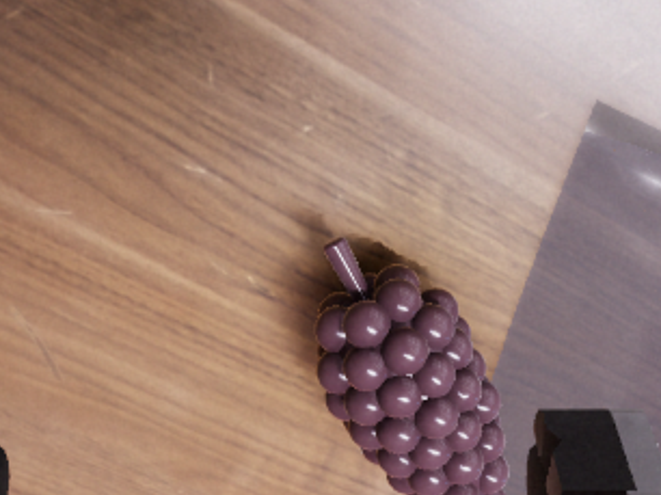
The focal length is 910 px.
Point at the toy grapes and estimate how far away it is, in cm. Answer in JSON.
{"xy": [426, 422], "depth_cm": 33.2}
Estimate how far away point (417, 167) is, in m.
0.354
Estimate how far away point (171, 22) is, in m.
0.331
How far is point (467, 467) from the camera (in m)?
0.344
